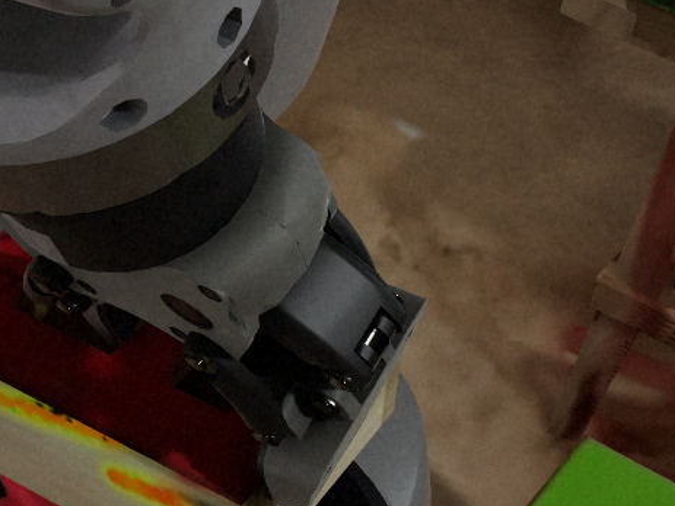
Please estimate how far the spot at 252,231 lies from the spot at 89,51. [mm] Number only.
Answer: 77
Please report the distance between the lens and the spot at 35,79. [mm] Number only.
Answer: 270
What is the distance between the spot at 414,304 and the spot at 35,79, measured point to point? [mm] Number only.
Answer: 160
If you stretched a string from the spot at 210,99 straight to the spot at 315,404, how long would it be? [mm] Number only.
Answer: 121
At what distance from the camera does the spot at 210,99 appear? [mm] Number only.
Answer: 290
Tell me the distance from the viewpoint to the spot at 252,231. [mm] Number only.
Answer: 338
